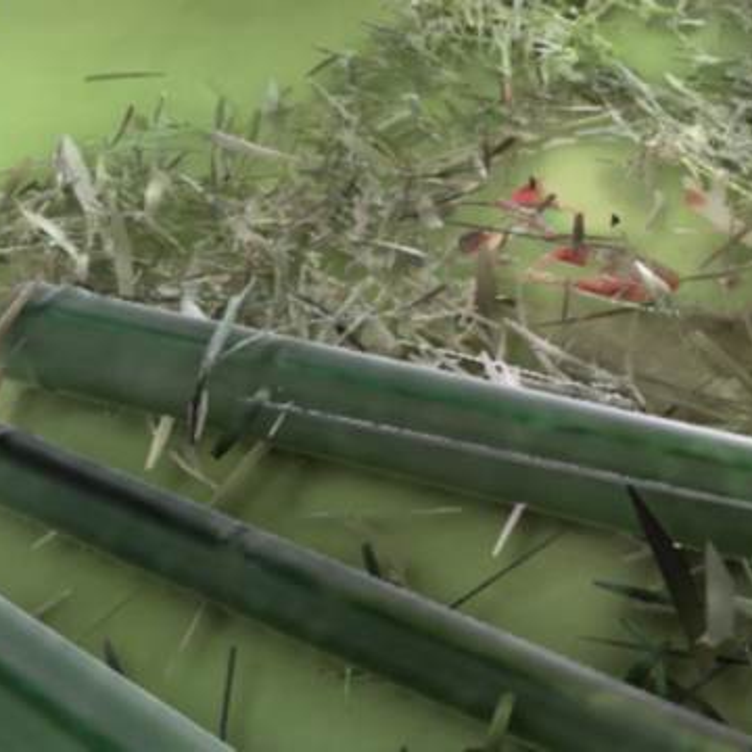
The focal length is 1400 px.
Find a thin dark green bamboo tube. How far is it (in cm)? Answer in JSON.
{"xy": [26, 477], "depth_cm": 38.6}
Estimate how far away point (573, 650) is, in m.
0.359
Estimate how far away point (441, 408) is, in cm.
38.3
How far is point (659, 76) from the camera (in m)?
0.559
